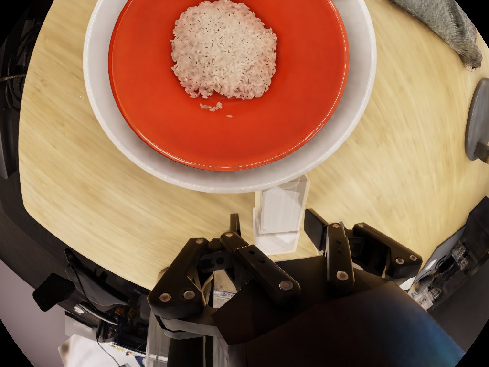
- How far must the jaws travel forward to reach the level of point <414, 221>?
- Approx. 3.8 centimetres.
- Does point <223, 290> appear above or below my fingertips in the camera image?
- Below.
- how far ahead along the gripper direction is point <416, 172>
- Approx. 0.5 centimetres.
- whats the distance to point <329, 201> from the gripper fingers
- Approx. 6.7 centimetres.
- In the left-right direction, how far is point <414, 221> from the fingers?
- 26.3 centimetres right.
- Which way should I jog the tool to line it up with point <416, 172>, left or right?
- Right.
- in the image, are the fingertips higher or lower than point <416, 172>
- Lower.
